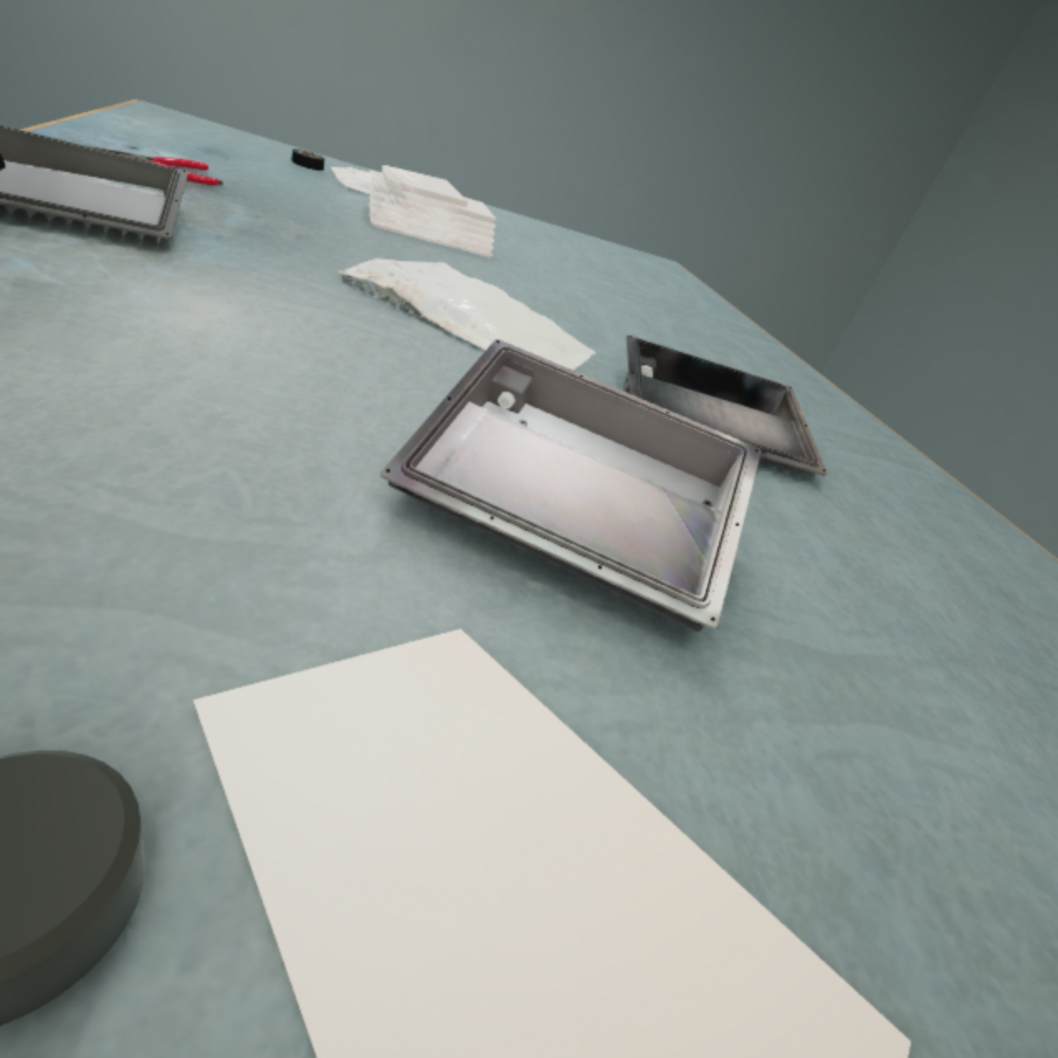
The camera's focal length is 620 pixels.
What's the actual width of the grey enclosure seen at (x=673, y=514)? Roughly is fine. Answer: Somewhere near 22 cm.
